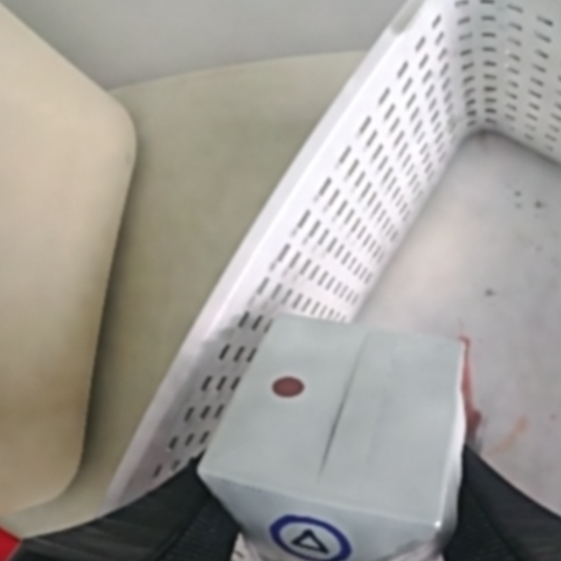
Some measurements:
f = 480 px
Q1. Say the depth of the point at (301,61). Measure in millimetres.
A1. The estimated depth of the point at (301,61) from the camera is 219mm.

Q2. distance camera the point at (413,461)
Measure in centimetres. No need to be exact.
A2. The distance from the camera to the point at (413,461) is 7cm.

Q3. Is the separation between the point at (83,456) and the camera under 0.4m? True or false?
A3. True

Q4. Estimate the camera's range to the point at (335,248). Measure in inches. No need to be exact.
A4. The depth of the point at (335,248) is 5in.

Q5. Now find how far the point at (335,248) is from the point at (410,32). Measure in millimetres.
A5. As the crow flies, the point at (410,32) to the point at (335,248) is 65mm.

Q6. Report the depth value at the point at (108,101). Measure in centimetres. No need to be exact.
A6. Along the camera's viewing axis, the point at (108,101) is 22cm out.

